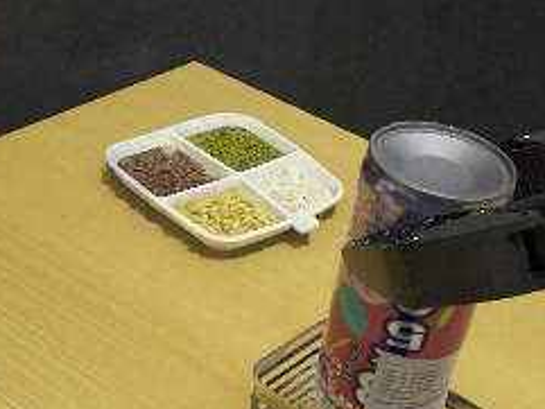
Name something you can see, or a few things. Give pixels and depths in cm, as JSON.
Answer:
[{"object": "white divided tray", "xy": [231, 166], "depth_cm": 75.5}]

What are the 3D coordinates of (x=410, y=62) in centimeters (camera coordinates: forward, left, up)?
(132.7, -21.7, 22.5)

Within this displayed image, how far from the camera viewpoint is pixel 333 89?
1401 mm

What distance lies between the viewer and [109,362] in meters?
0.566

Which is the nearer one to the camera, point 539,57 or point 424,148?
point 424,148

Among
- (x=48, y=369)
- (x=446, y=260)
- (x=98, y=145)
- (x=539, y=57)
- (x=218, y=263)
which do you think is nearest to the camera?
(x=446, y=260)

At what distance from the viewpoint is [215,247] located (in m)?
0.670

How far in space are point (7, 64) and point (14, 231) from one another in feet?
0.885

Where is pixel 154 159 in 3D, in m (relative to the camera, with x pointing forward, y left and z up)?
(0.748, 0.100, 0.039)

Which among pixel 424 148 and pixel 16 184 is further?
pixel 16 184

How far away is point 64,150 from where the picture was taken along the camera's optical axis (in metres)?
0.779

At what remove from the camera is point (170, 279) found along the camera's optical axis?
0.644 meters

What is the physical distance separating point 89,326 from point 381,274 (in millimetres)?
325

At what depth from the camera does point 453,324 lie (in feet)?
1.176

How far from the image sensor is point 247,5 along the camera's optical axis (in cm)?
116.4

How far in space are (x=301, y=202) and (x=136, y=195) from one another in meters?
0.139

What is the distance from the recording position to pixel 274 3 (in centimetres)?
122.3

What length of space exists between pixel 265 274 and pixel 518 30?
769 millimetres
